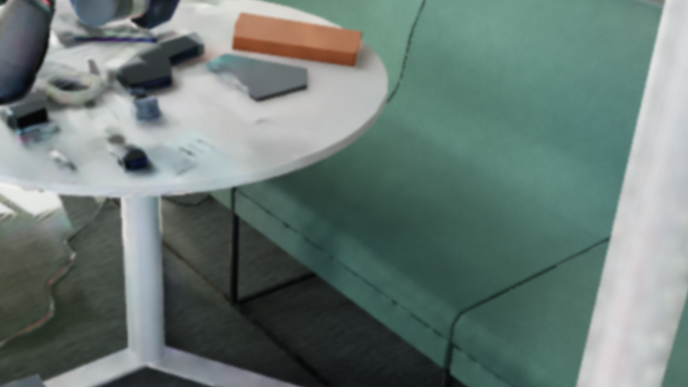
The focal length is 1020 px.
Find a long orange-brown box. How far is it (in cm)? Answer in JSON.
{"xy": [279, 41], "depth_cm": 208.4}
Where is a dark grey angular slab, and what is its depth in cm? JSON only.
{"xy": [250, 71], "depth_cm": 199.7}
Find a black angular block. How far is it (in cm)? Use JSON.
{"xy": [145, 77], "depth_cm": 193.0}
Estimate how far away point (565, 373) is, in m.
1.746
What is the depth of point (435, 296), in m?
1.947
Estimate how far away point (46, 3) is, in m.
1.383
